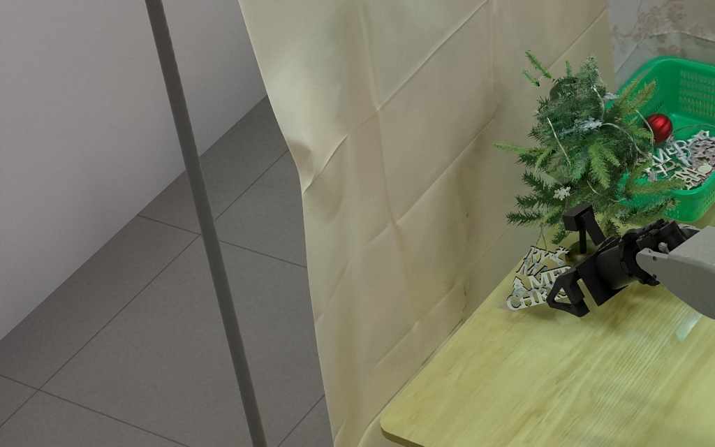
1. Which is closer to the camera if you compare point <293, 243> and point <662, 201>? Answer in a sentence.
The nearer one is point <662, 201>.
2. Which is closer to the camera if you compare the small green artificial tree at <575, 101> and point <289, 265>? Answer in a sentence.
The nearer one is the small green artificial tree at <575, 101>.
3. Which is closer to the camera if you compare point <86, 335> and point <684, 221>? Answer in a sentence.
The nearer one is point <684, 221>.
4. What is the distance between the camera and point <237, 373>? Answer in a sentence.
The camera is 9.8 feet from point <237, 373>.
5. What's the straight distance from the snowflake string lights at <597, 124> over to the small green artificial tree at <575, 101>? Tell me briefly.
approx 0.2 feet
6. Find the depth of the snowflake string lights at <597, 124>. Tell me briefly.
Looks like 10.5 feet.
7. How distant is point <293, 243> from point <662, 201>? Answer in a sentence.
It's about 5.5 feet.
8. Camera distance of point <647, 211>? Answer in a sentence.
It's roughly 10.7 feet from the lens.
